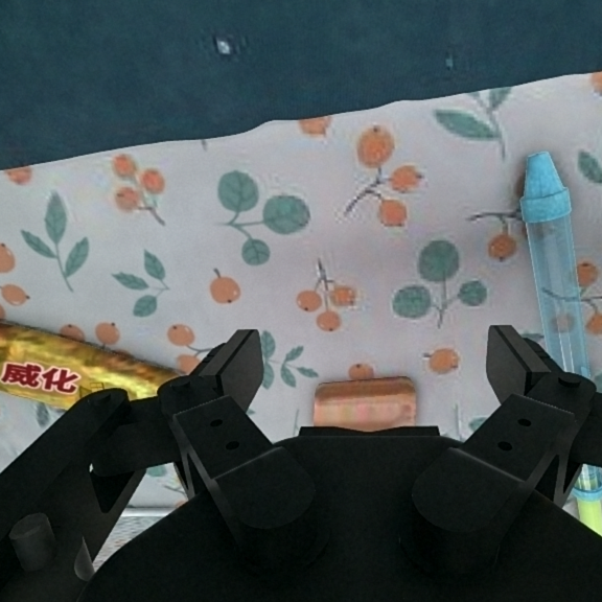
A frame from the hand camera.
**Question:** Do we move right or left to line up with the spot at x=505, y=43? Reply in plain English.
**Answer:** Pretty sure it's right.

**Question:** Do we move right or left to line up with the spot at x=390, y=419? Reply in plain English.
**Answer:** Pretty sure it's right.

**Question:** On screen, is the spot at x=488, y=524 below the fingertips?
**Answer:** Yes.

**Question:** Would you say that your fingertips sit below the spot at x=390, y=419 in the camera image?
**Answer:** No.

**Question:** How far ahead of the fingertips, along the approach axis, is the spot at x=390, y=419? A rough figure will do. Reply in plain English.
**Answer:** 7 inches along the approach axis.

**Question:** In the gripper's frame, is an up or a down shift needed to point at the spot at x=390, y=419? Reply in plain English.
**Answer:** Go down.

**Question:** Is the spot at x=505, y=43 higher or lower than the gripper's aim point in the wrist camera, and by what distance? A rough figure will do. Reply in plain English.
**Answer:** 6 inches up in the wrist view.

